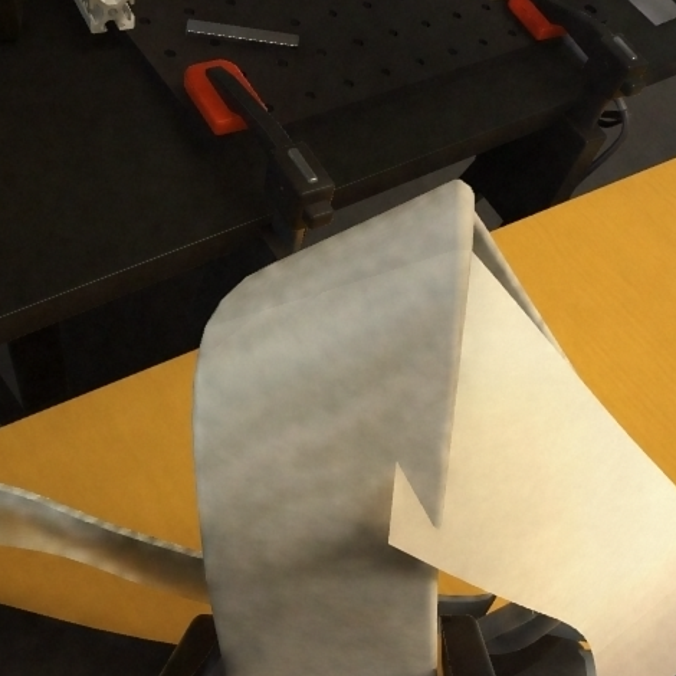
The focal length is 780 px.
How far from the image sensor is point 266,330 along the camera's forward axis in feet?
0.27

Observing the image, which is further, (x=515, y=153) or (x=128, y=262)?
(x=515, y=153)

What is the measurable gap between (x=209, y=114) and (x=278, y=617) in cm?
28.9

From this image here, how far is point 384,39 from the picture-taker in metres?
0.44

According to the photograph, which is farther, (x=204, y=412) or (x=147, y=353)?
(x=147, y=353)

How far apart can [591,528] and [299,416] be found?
62mm

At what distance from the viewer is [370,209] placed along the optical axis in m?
1.77

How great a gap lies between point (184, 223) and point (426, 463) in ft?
0.93

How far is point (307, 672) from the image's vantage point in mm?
118

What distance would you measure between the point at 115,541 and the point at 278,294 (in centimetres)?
15.5

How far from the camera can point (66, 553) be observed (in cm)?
24.6

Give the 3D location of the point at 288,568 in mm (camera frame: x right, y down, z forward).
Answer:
(-6, 30, 100)

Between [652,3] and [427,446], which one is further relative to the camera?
[652,3]

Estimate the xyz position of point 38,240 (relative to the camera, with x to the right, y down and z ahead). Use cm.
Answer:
(-12.5, -4.0, 33.0)

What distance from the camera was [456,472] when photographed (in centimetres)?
9.4

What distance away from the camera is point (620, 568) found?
0.433ft

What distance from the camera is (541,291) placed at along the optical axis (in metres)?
0.43

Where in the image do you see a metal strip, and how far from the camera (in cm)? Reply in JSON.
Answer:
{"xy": [223, 29], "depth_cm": 40.4}
